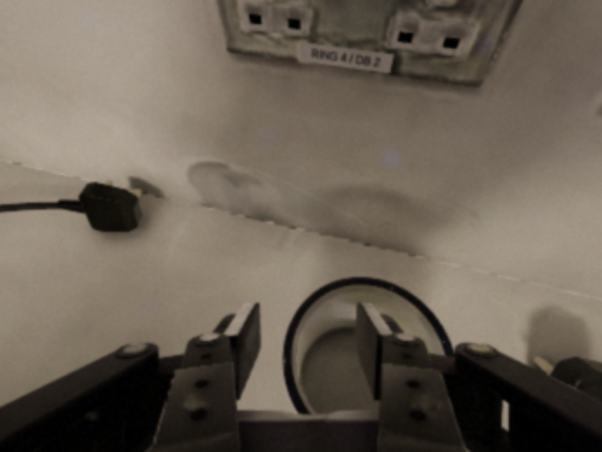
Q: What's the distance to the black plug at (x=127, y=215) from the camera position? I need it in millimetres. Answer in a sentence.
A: It's 290 millimeters away.
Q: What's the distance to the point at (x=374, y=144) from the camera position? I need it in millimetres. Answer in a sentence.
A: It's 202 millimeters away.
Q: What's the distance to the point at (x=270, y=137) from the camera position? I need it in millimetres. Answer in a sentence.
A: It's 225 millimeters away.
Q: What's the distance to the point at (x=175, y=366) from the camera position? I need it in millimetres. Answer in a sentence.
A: It's 81 millimeters away.
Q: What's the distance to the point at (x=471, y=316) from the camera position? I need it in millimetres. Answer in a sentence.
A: It's 248 millimeters away.
